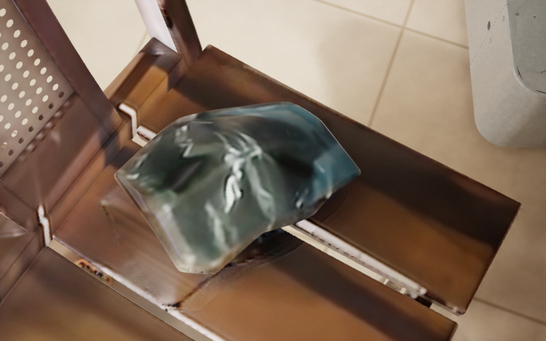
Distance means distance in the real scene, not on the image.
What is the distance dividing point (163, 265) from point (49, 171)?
0.14 meters

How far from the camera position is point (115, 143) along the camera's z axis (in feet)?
2.32

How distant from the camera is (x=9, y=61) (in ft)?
1.71

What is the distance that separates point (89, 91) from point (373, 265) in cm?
31.9

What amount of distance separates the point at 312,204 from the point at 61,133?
237 millimetres

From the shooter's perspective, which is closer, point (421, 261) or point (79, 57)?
point (79, 57)

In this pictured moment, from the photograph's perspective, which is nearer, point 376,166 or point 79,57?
point 79,57

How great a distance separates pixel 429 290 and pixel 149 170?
0.967 ft

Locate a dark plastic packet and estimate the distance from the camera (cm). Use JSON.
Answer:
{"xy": [241, 160], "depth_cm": 59.5}

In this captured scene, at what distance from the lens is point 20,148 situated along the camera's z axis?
0.59m

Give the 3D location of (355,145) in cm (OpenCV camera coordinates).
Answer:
(8.7, -2.6, 71.9)

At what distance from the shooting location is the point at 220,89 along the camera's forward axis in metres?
0.74

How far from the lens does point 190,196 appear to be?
0.59 meters

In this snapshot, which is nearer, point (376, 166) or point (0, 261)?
point (0, 261)

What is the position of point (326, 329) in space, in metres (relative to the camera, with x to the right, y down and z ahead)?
(0.052, 0.153, 0.656)

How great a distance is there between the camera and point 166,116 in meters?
0.72

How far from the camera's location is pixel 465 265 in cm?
67.7

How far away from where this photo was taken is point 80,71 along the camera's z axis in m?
0.60
